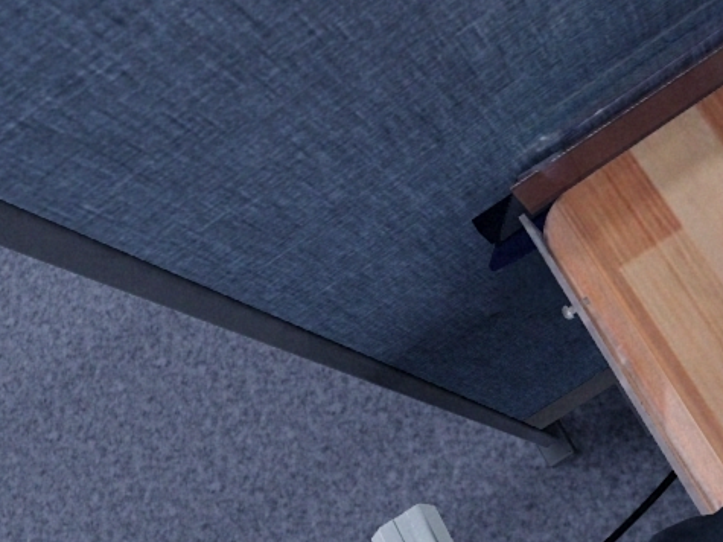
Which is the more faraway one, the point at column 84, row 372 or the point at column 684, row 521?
It would be the point at column 84, row 372.
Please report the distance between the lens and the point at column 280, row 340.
About 51.9 cm from the camera.
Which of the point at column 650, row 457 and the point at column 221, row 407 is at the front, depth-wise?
It's the point at column 650, row 457.
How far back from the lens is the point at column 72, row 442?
Roughly 124.0 cm.
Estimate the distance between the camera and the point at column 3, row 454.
Looks like 127.5 cm.
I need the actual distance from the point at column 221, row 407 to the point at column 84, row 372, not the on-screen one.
Just about 19.0 cm.
